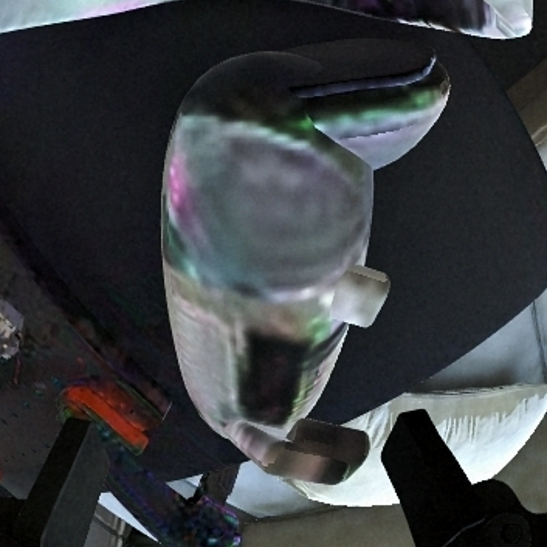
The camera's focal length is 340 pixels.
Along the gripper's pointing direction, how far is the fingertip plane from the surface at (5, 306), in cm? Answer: Around 3.3 cm
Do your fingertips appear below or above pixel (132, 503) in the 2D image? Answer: Above
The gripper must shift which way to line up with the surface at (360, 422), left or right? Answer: Right
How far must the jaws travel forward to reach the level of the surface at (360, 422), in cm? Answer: Around 22.4 cm
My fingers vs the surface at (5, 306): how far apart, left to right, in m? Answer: Left by 0.095 m
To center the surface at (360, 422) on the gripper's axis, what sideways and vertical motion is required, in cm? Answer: Right by 16.5 cm and down by 27.8 cm
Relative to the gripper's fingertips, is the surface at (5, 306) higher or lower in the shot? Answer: Higher
